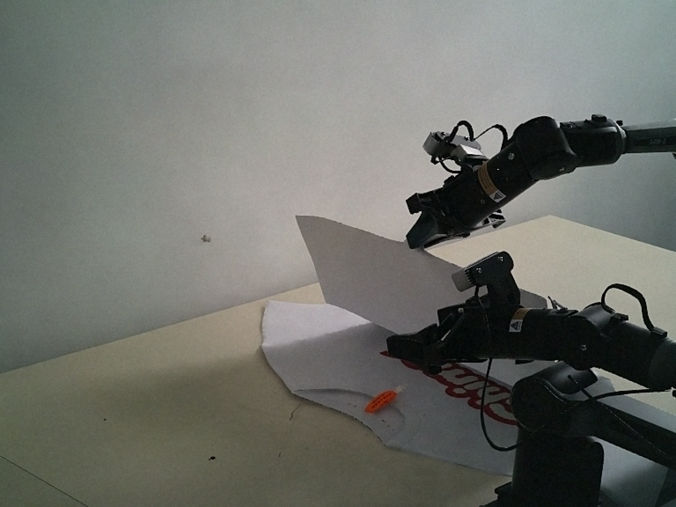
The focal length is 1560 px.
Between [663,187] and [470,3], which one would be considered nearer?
[470,3]

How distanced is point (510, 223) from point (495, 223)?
2.827ft

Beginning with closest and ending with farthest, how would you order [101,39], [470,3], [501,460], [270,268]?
[501,460], [101,39], [270,268], [470,3]

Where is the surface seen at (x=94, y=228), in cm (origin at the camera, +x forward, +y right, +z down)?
(215.6, -33.5, -3.5)

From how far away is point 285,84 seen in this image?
7.719 ft

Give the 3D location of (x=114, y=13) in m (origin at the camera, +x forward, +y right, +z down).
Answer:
(2.084, -0.297, -0.320)

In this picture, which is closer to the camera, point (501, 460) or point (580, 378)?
point (580, 378)

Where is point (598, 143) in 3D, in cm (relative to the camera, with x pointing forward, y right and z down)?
(188.8, 31.5, -13.3)

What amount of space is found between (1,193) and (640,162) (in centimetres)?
153.0

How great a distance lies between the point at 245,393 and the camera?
82.07 inches

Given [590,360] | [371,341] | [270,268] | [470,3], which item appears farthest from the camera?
[470,3]

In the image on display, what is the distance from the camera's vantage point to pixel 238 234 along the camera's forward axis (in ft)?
7.751

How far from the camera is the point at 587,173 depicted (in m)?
3.013

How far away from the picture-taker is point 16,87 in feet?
6.564

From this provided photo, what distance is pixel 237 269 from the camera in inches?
93.73

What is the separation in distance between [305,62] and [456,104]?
0.386 meters

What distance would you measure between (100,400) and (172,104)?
439 mm

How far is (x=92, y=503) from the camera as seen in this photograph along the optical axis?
176.8 cm

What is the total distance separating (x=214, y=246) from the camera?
2.333 meters

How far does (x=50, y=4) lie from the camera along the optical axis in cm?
200.6

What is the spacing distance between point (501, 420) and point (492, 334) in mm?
346

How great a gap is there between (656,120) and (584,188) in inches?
9.82
